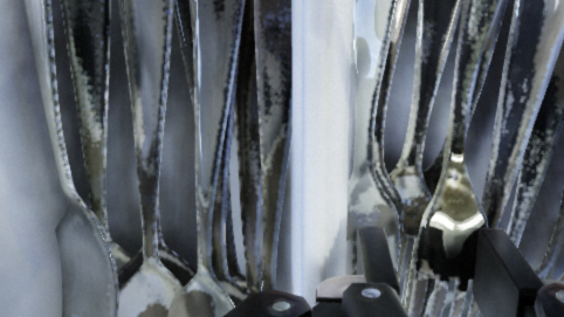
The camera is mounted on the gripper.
distance from the fork seen at (458, 247) to the surface at (438, 158) is roughly 2.7 centimeters
The estimated distance from the surface at (184, 236) to the surface at (485, 194) is 10.2 centimeters.
How much farther the surface at (184, 236) is than the surface at (438, 158) from the camera: 3.3 centimeters.
Checking the surface at (424, 9) against the surface at (353, 202), the farther from the camera turns out to be the surface at (353, 202).
